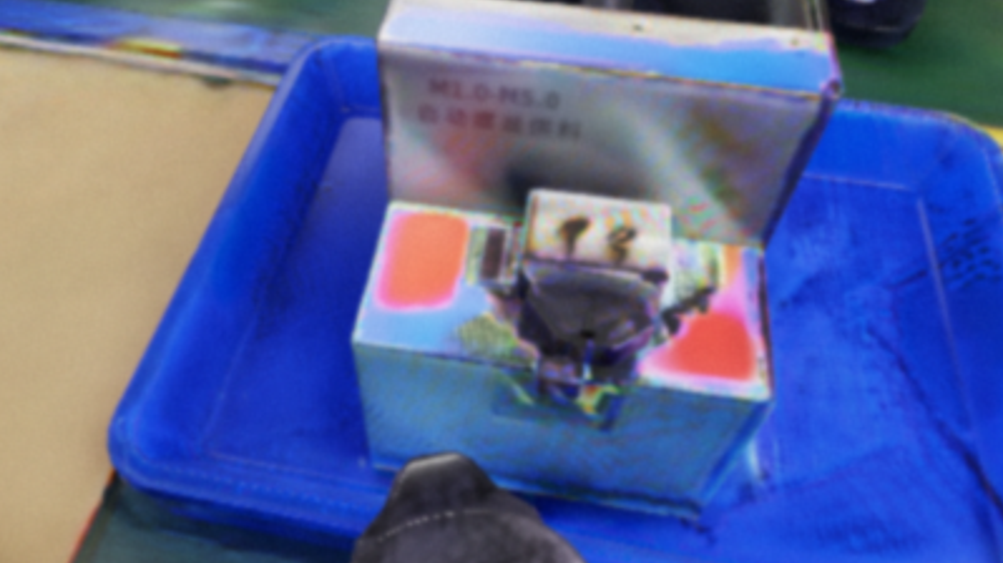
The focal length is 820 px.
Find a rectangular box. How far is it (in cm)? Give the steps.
Position in the image: (546, 28)
Endpoints: (385, 161), (791, 195)
Apparent size = √((791 − 385)² + (195 − 161)²) = 407 px
Real size ≈ 12.4 cm
Depth = focal length × real size / apparent size = 820 × 12.4 / 407 = 25.0 cm
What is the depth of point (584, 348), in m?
0.229
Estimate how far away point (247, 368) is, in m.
0.339
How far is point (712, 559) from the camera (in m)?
0.289
